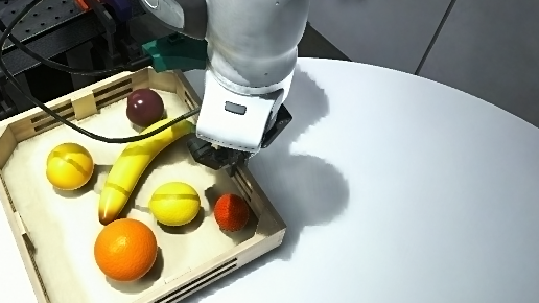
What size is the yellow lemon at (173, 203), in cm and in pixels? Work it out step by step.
True size ≈ 6.3 cm
Edges: (148, 203), (200, 203)
Apparent size = 200 − 148 = 52 px
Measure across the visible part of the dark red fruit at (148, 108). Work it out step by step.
True size ≈ 5.1 cm
Edges: (126, 108), (163, 108)
Apparent size = 163 − 126 = 37 px
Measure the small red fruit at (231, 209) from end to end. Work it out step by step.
True size ≈ 4.5 cm
Edges: (231, 194), (231, 231)
Apparent size = 231 − 194 = 37 px
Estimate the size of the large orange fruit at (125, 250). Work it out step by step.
True size ≈ 6.8 cm
Edges: (125, 218), (125, 281)
Apparent size = 281 − 218 = 63 px
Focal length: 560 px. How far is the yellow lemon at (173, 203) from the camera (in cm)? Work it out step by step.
Depth = focal length × true size / apparent size = 560 × 6.3 / 52 = 67.8 cm
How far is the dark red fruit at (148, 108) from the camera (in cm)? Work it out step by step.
Depth = focal length × true size / apparent size = 560 × 5.1 / 37 = 77.2 cm
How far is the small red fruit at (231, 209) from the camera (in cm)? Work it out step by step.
Depth = focal length × true size / apparent size = 560 × 4.5 / 37 = 68.1 cm
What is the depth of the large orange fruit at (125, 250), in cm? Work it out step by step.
Depth = focal length × true size / apparent size = 560 × 6.8 / 63 = 60.4 cm
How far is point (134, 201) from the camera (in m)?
0.72
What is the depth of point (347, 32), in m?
1.80
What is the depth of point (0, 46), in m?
0.55
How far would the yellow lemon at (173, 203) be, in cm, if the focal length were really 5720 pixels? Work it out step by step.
Depth = focal length × true size / apparent size = 5720 × 6.3 / 52 = 693.0 cm
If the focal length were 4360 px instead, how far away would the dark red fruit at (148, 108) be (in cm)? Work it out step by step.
Depth = focal length × true size / apparent size = 4360 × 5.1 / 37 = 601.0 cm
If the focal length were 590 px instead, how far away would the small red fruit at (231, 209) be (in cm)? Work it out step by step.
Depth = focal length × true size / apparent size = 590 × 4.5 / 37 = 71.8 cm
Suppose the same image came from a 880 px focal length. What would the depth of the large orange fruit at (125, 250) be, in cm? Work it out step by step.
Depth = focal length × true size / apparent size = 880 × 6.8 / 63 = 95.0 cm
